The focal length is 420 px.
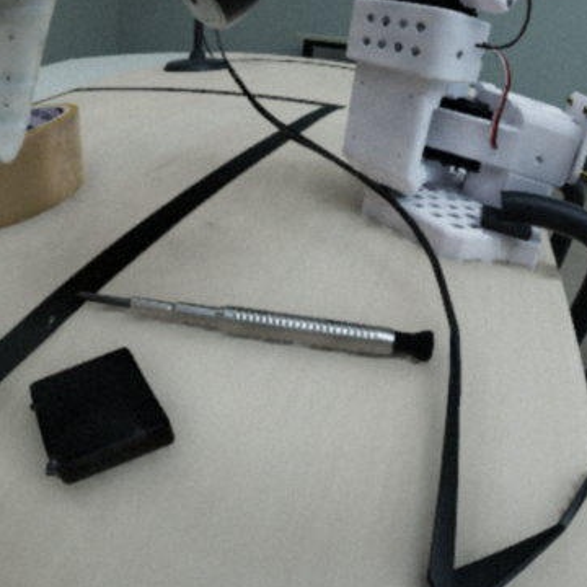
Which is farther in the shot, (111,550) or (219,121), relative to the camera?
(219,121)

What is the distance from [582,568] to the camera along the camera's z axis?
66 millimetres

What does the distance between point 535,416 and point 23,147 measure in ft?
0.79

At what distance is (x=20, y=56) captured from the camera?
0.08 m

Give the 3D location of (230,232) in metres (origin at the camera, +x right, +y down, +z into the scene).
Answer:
(-0.028, -0.026, 0.180)

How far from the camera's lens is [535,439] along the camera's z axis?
9.8 centimetres

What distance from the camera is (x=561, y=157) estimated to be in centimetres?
15.5

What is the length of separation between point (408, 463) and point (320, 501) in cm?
2.4

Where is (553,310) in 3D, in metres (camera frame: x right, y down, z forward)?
(0.104, 0.006, 0.147)

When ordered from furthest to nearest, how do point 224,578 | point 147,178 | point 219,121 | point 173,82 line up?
point 173,82
point 219,121
point 147,178
point 224,578

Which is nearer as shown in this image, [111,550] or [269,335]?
[111,550]

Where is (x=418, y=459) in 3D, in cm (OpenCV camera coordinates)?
(3.0, 4.1, 9.5)

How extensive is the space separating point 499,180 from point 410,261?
6.3 cm

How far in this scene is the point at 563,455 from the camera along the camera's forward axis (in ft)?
0.30

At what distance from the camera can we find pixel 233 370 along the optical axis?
0.384 ft

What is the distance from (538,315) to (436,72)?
10.1 cm

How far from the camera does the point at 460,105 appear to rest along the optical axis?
6.75 inches

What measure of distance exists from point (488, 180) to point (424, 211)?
0.131 ft

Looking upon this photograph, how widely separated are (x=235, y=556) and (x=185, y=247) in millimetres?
124

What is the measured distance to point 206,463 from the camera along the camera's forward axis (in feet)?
0.30

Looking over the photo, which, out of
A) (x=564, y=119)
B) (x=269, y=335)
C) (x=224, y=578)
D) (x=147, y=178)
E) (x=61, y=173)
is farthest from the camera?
(x=147, y=178)

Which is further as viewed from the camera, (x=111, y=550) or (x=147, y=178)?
(x=147, y=178)

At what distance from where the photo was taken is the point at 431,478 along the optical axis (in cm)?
9.0
